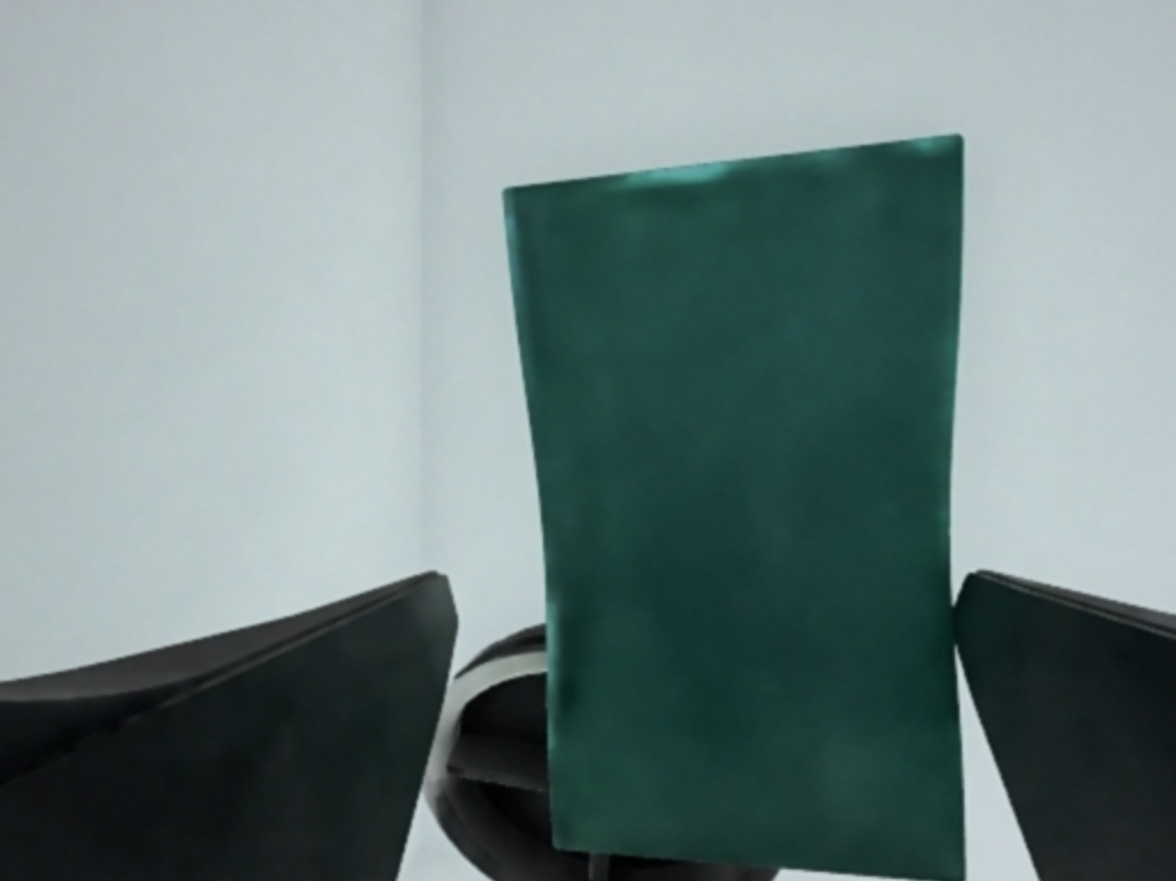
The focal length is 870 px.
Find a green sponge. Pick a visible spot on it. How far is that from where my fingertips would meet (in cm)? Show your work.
Where the fingertips would meet: pixel (705, 594), depth ≈ 12.6 cm
Green sponge: pixel (799, 555), depth ≈ 13.2 cm
Forward = object depth - fingertip depth = 13.2 - 12.6 = 0.6 cm
Right of the fingertips ≈ 1.5 cm
Down from the fingertips ≈ -0.5 cm
Straight-line distance = √(forward² + right² + down²) = √(0.6² + 1.5² + (-0.5)²) = 1.7 cm
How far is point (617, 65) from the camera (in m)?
0.142
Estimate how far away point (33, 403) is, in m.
0.089
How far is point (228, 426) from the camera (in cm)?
12.1
